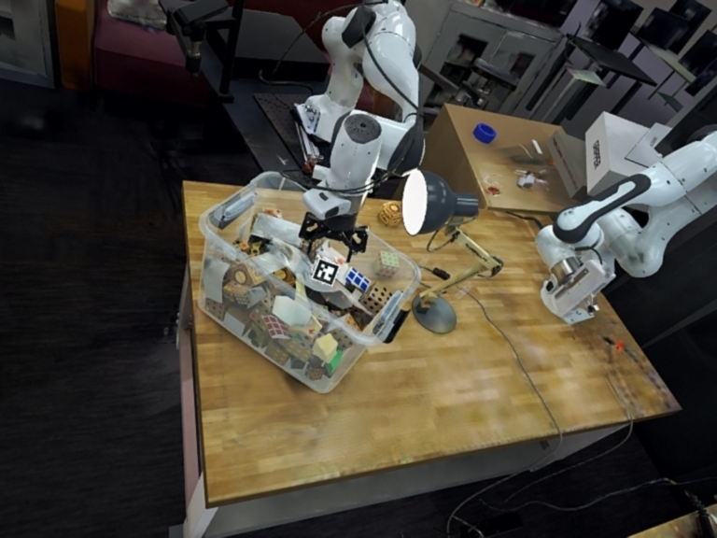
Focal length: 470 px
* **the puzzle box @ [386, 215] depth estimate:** 1.59 meters.
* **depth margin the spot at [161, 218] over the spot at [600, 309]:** 0.46 meters.
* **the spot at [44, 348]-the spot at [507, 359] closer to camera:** The spot at [507, 359].
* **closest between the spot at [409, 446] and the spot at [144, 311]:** The spot at [409, 446].
